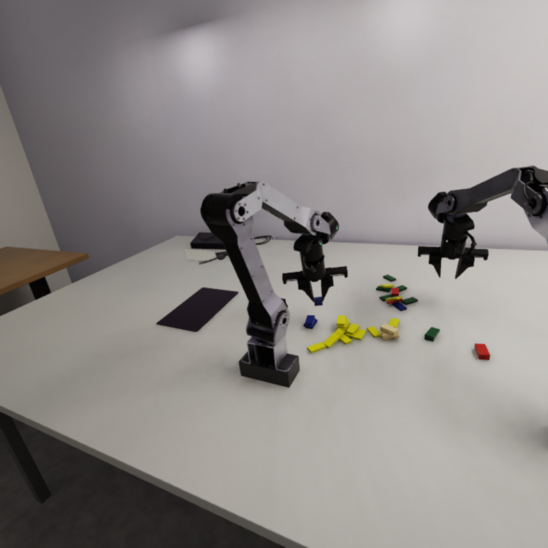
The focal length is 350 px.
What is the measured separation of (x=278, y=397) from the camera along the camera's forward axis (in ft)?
2.391

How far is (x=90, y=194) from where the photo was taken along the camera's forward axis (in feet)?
7.056

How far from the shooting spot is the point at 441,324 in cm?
91.5

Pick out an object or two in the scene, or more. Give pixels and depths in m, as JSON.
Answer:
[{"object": "mat", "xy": [193, 310], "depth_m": 1.124}]

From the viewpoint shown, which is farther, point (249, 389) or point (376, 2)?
point (376, 2)

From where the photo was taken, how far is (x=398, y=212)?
144.4 cm

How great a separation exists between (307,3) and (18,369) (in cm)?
151.9

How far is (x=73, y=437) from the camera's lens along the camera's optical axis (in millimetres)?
687

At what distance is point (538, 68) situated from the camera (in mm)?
1098

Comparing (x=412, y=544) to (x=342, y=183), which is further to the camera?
(x=342, y=183)

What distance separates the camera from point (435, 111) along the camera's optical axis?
1254 millimetres

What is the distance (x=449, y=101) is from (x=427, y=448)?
3.797ft

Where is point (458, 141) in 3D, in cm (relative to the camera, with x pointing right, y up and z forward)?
(66.5, 47.7, 126.1)

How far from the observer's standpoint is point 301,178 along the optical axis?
5.107 ft

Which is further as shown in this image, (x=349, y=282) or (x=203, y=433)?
(x=349, y=282)

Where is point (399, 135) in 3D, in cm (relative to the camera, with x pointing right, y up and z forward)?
(47.7, 52.5, 133.2)

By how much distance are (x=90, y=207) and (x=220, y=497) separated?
2116 millimetres

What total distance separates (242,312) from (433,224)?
0.869m
